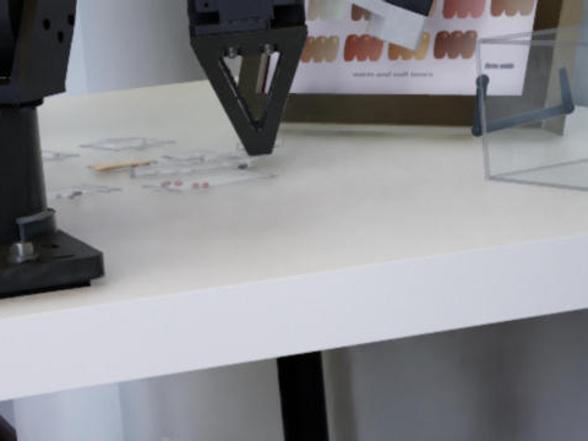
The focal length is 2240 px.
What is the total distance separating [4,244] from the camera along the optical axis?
40.12 inches

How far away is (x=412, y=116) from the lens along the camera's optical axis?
1.41m

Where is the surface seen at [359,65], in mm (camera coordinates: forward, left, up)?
(1460, -43, 101)

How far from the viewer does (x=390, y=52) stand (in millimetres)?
1441

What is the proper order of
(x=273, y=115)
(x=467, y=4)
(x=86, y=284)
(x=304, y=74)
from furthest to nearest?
(x=304, y=74)
(x=467, y=4)
(x=273, y=115)
(x=86, y=284)

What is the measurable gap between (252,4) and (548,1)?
18.9 cm

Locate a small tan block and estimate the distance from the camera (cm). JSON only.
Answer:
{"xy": [123, 163], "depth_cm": 137.1}

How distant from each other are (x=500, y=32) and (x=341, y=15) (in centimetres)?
14.3

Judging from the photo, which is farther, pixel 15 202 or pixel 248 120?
pixel 248 120

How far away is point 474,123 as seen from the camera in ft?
3.89

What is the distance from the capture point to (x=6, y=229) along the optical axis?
1.02 metres

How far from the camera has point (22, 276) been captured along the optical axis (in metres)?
0.95

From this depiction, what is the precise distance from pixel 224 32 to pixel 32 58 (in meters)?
0.28

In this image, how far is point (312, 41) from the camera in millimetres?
1496

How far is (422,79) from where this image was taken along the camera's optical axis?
1.42 metres

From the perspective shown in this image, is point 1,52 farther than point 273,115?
No

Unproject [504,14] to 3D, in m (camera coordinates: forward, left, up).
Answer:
(1.378, -0.129, 0.127)

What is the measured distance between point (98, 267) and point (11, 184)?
0.257 ft
